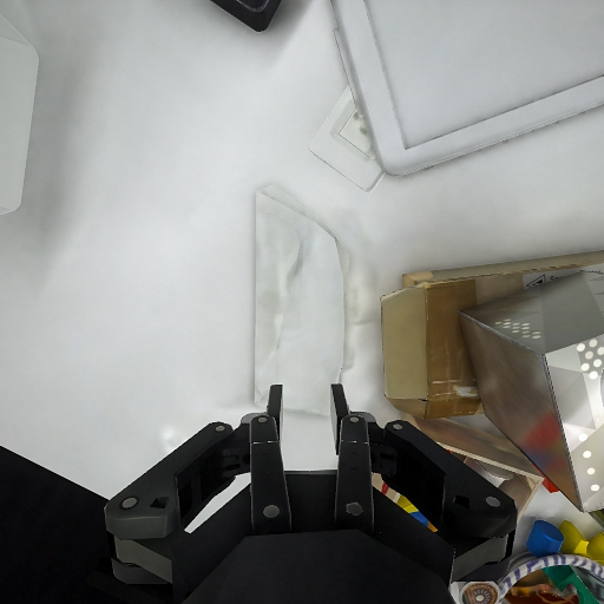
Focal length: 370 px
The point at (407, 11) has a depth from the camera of 12.6 inches.
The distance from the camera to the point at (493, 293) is 13.1 inches.
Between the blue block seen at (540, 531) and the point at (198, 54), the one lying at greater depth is the blue block seen at (540, 531).
